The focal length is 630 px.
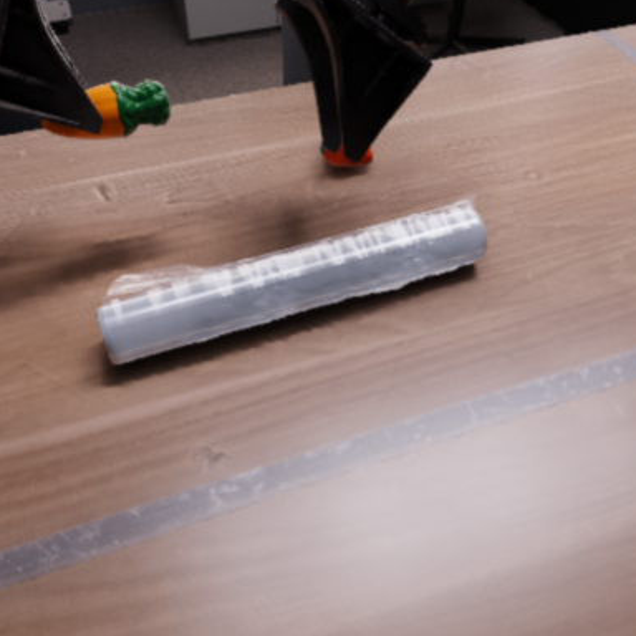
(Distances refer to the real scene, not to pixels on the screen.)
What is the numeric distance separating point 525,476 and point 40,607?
0.30 meters

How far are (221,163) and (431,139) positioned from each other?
0.22 metres

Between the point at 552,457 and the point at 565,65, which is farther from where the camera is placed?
the point at 565,65

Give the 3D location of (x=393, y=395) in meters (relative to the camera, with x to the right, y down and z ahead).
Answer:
(0.052, 0.054, 0.444)

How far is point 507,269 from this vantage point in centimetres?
52.8

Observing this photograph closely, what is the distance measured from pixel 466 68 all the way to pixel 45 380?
1.937 ft

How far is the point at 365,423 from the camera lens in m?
0.43

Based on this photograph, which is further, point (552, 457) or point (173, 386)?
point (173, 386)

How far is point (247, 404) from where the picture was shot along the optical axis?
43.6 centimetres

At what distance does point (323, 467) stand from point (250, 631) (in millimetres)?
106

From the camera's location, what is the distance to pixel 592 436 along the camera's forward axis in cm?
42.6

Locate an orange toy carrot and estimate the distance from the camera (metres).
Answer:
(128, 108), 0.449 metres

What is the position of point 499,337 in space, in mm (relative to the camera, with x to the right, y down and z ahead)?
(136, 14, 480)

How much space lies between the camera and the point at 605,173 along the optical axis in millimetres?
617

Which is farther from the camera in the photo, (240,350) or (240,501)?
(240,350)

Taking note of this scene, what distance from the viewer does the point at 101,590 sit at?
353mm

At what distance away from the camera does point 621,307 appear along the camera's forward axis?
1.648 ft

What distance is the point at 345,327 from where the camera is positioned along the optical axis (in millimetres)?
484
